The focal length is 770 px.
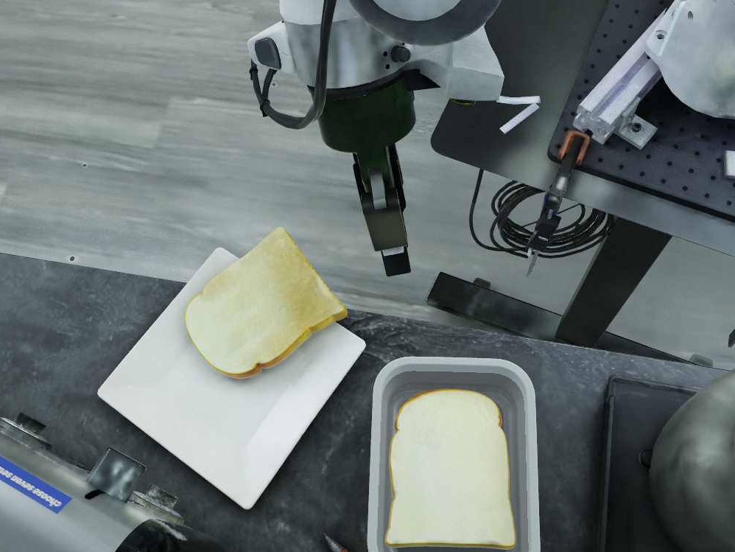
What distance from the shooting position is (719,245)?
88.1 cm

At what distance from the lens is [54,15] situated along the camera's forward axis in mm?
2075

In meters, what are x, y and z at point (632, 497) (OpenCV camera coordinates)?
(0.226, 0.188, 0.654)

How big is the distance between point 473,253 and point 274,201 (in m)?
0.477

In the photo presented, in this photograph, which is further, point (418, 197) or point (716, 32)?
point (418, 197)

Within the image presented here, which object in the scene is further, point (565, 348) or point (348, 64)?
point (565, 348)

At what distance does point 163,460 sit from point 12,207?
4.463 ft

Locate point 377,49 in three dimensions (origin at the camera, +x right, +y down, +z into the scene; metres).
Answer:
(0.007, -0.154, 0.524)

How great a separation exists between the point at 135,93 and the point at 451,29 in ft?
5.552

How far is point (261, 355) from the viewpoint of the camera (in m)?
0.703

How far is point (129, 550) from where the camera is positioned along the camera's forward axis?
1.622ft

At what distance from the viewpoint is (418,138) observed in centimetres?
183.6

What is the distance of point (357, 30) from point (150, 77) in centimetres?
159.3

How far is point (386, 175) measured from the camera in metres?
0.578

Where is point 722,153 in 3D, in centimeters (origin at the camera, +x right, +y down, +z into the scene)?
(42.0, -14.5, 90.9)

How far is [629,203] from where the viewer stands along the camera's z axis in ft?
2.980

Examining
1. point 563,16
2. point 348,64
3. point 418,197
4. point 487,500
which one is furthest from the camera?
point 418,197

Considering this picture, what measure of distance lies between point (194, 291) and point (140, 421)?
0.436 feet

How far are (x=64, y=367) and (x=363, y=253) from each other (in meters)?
1.031

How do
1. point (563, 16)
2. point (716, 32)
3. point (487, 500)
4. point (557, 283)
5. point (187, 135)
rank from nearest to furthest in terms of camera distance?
point (487, 500)
point (716, 32)
point (563, 16)
point (557, 283)
point (187, 135)

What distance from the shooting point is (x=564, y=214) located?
1728mm

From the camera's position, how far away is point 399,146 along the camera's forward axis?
72.11 inches

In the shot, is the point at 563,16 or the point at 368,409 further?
the point at 563,16
